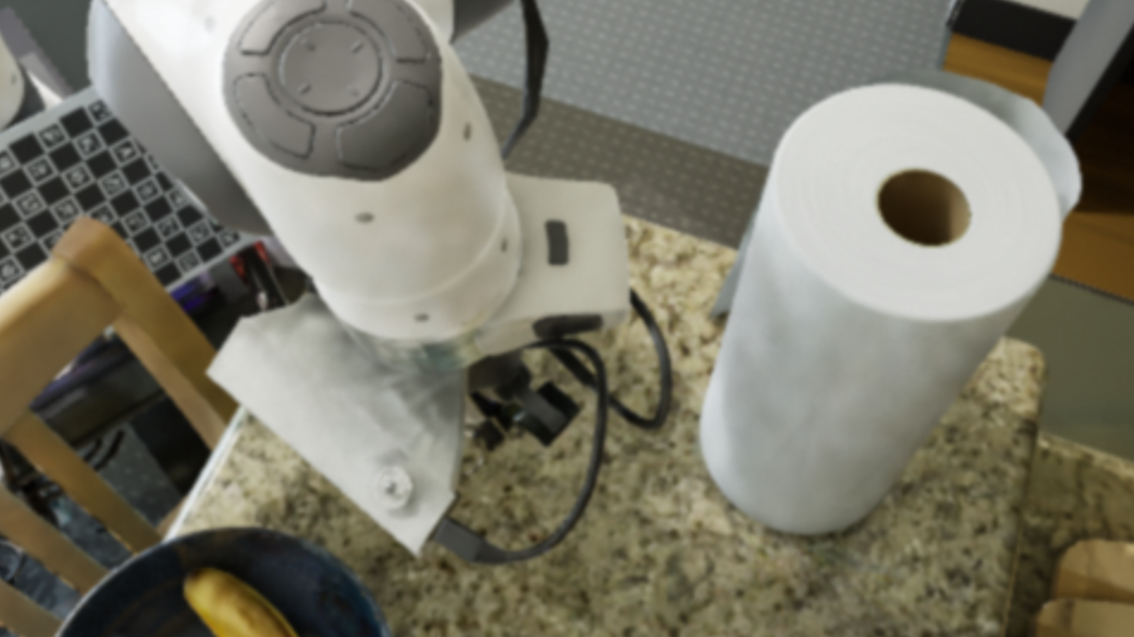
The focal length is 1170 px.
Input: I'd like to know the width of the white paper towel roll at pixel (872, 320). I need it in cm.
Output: 12.9 cm
